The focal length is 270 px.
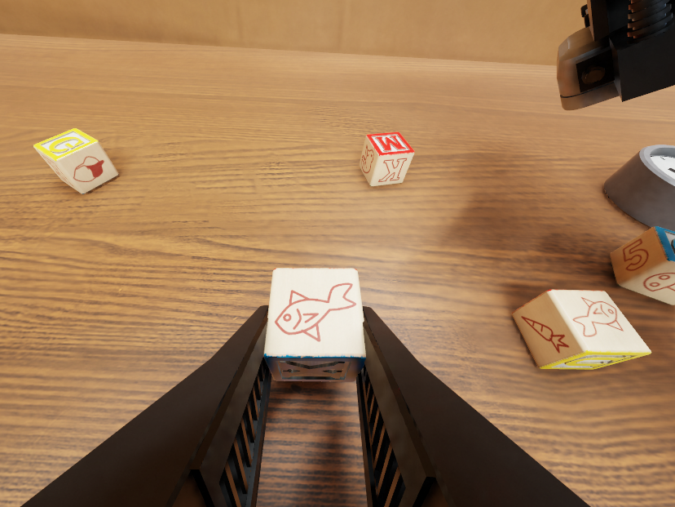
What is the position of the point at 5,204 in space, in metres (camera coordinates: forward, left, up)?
(0.160, 0.237, 0.035)

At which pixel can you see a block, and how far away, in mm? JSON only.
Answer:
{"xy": [313, 333], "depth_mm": 78}

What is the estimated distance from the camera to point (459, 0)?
1.216 feet

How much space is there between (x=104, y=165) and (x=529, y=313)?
29.3cm

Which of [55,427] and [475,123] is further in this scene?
[475,123]

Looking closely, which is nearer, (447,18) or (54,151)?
(54,151)

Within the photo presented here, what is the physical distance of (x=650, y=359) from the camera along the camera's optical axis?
0.166 m

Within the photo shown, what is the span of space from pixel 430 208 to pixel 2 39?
62.6 centimetres

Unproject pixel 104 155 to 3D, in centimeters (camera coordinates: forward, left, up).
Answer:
(17.4, 17.4, 7.3)

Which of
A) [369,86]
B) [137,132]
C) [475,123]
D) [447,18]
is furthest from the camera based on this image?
[447,18]

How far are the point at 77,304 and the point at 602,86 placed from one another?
0.262m

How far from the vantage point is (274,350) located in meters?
0.074

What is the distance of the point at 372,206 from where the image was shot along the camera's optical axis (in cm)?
20.9

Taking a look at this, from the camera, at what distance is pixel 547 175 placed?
0.263 meters

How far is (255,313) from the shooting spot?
0.086 meters

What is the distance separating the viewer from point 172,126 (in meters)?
0.239

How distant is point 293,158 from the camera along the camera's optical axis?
0.759ft

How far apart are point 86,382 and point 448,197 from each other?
0.257 metres
